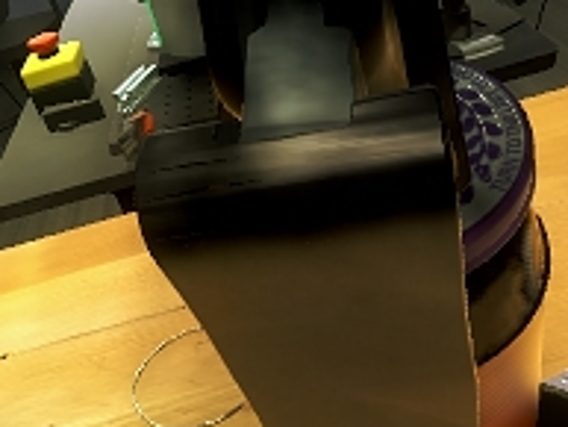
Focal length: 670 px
> checking depth order, point (481, 154) or point (228, 425) nearer the camera?
point (481, 154)
> What's the distance to point (275, 419) from the camera position? [cm] Digits only.
8.0
> Point (228, 425) is how far from point (566, 242)? [cm] Digits only.
22.8
> Which object lies further away from the lens, point (292, 266) or point (566, 242)?
point (566, 242)
